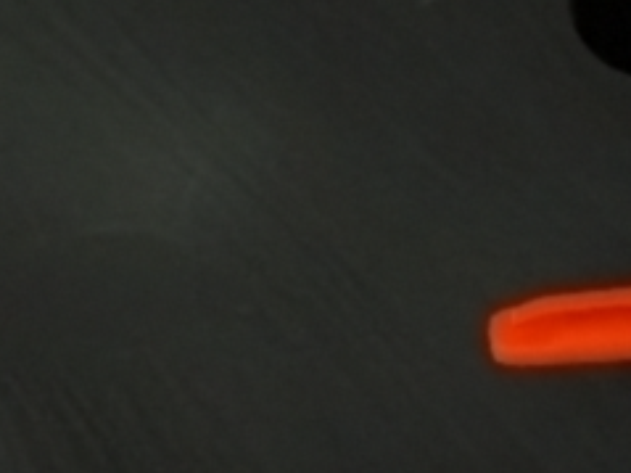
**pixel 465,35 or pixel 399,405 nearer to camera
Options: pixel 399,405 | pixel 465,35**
pixel 399,405

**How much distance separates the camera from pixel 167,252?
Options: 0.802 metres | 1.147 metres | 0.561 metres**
0.802 metres

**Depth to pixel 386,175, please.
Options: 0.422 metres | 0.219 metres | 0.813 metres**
0.813 metres

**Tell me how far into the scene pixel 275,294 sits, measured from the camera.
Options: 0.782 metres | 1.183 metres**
0.782 metres

